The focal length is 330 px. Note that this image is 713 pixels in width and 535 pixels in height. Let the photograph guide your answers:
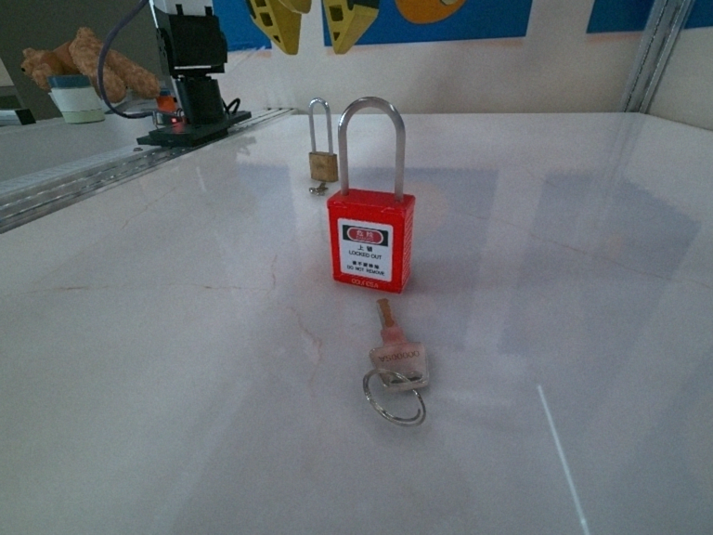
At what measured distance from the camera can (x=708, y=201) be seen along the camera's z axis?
0.260m

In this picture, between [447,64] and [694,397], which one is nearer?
[694,397]

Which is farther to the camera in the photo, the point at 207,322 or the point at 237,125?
the point at 237,125

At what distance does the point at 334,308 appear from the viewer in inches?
6.32

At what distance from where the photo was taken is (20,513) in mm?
90

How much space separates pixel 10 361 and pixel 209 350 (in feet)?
0.268

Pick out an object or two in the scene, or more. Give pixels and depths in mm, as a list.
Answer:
- jar [77,92]: 669 mm
- red padlock [354,214]: 154 mm
- brass padlock [319,162]: 321 mm
- large key [399,362]: 126 mm

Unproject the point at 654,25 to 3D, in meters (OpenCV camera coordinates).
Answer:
(0.547, -0.445, 0.608)

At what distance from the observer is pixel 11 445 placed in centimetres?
10.6

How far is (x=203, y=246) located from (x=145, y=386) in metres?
0.114

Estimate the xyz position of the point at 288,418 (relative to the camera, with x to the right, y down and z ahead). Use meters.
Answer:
(-0.023, 0.051, 0.112)

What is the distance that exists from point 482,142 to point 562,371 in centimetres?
41.2

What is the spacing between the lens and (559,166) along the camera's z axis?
0.352 m

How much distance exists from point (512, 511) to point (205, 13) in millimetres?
596

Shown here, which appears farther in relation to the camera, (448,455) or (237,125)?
(237,125)

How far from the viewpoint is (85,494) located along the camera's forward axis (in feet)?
0.306

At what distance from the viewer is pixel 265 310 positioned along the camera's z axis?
0.161 m

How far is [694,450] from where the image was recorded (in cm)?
9.9
